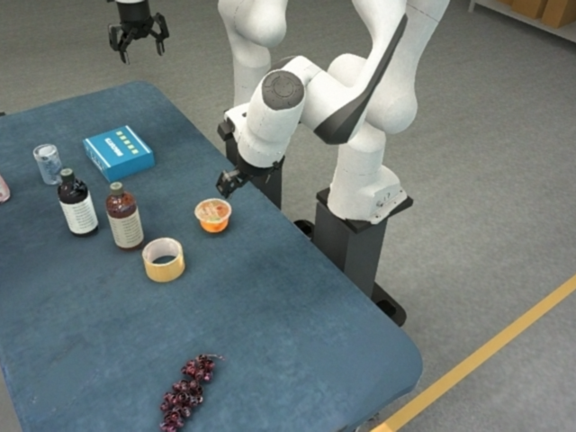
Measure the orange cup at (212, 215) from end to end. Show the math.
Actual size ≈ 8.3 cm
Opposite edges: (195, 215), (229, 215)
Apparent size = 229 - 195 = 34 px
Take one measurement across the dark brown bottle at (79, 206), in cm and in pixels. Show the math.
Actual size ≈ 6.6 cm
Opposite edges: (64, 212), (92, 203)
Apparent size = √((92 - 64)² + (212 - 203)²) = 29 px
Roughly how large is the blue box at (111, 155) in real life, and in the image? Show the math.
Actual size ≈ 15.0 cm
Opposite edges: (93, 162), (144, 143)
Apparent size = √((144 - 93)² + (162 - 143)²) = 54 px
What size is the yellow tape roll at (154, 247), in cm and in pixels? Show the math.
Actual size ≈ 10.4 cm
Opposite edges: (159, 238), (168, 281)
Apparent size = √((168 - 159)² + (281 - 238)²) = 44 px
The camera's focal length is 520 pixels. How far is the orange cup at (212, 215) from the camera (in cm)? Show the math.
Distance = focal length · actual size / apparent size = 520 · 8.3 / 34 = 126.9 cm
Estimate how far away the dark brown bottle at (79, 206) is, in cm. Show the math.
Distance = focal length · actual size / apparent size = 520 · 6.6 / 29 = 118.3 cm
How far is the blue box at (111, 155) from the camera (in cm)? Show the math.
Distance = focal length · actual size / apparent size = 520 · 15.0 / 54 = 144.4 cm
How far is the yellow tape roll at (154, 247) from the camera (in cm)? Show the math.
Distance = focal length · actual size / apparent size = 520 · 10.4 / 44 = 122.9 cm
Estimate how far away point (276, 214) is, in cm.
136.2
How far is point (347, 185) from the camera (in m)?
1.29
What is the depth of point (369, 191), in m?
1.29
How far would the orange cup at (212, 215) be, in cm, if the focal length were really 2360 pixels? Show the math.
Distance = focal length · actual size / apparent size = 2360 · 8.3 / 34 = 576.1 cm
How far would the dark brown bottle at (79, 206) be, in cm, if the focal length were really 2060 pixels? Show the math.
Distance = focal length · actual size / apparent size = 2060 · 6.6 / 29 = 468.8 cm
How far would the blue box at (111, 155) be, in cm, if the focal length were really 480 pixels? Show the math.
Distance = focal length · actual size / apparent size = 480 · 15.0 / 54 = 133.3 cm
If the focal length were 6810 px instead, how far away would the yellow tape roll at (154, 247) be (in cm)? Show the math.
Distance = focal length · actual size / apparent size = 6810 · 10.4 / 44 = 1609.6 cm
